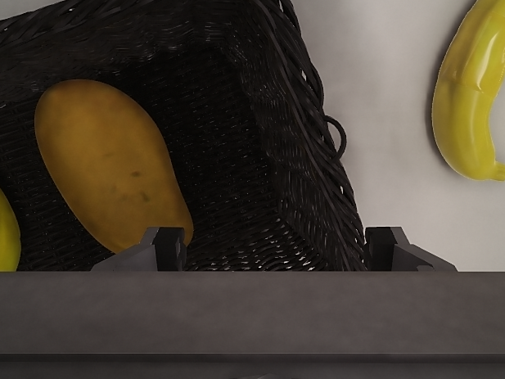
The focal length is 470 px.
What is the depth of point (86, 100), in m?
0.243
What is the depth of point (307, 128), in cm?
21.8
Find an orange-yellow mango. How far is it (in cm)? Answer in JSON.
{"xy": [90, 121], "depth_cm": 24.1}
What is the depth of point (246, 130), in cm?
30.1
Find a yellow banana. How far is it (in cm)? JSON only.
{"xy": [461, 69], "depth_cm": 28.6}
